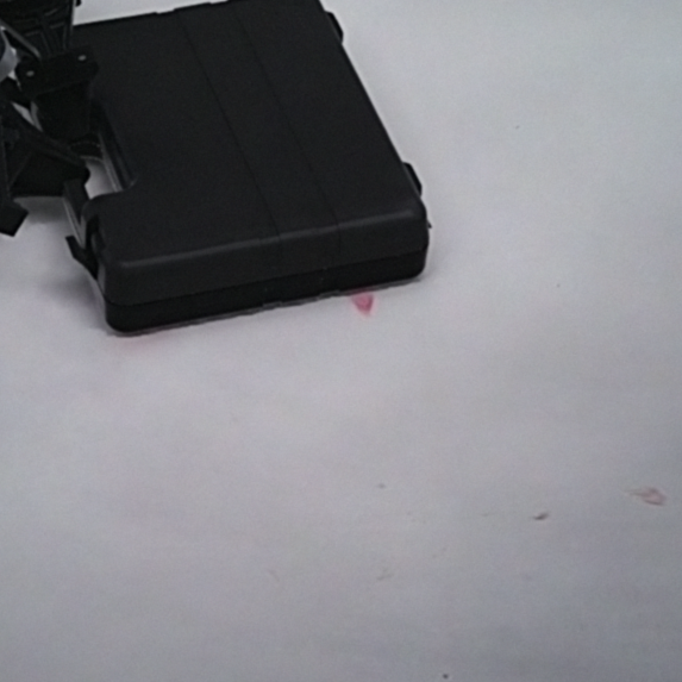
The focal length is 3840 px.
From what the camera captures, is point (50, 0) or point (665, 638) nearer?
point (665, 638)

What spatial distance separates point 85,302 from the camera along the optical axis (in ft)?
8.07

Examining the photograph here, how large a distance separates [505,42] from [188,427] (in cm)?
45.4

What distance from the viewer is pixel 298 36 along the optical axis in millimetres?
2581

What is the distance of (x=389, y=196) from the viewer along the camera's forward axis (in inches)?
96.43

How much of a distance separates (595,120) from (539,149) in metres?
0.05

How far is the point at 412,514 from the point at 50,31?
0.41 meters

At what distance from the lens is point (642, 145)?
8.489 feet

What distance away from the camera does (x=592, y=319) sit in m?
2.45

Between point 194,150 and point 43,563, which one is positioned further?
point 194,150

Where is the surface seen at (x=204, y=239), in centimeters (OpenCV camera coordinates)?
(-8.6, -6.4, 241.6)

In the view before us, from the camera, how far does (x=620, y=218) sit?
2.53m

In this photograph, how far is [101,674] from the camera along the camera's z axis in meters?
2.21

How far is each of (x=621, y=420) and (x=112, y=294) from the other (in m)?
0.33

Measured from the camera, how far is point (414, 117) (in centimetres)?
261.0

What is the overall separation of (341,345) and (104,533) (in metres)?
0.22

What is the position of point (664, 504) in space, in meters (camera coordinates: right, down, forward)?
(0.195, 0.098, 2.320)

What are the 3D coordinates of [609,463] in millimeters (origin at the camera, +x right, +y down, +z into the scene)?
(164, 75, 2347)

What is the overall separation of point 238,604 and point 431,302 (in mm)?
299

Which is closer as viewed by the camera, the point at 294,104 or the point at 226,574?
the point at 226,574

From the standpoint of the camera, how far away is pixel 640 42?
2.68m
